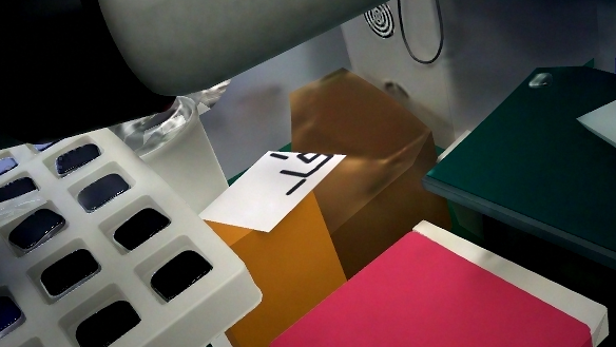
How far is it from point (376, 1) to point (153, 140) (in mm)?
1022

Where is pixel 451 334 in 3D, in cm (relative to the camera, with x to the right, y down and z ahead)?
(18.3, 20.5, 78.6)

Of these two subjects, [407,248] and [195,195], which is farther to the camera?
[195,195]

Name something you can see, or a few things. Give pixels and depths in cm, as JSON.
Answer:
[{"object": "white sign sheet", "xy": [256, 195], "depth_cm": 116.4}, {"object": "crumpled translucent strip", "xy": [11, 213], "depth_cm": 62.3}]

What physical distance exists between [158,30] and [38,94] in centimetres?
5.4

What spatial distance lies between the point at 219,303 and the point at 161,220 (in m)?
0.112

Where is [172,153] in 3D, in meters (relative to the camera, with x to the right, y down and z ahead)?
(-0.241, -0.036, 1.106)

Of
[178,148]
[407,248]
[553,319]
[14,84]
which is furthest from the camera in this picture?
[178,148]

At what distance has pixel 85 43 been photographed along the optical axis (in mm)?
222

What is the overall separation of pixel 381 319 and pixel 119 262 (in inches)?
16.00

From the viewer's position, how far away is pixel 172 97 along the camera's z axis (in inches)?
10.73

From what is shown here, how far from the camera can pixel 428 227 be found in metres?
0.955

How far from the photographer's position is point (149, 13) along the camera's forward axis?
22.0cm

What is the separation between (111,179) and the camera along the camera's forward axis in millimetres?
646

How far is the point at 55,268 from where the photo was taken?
0.566m

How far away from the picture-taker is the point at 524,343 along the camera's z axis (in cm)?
74.5

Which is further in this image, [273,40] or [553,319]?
[553,319]

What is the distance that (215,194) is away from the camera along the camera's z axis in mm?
1209
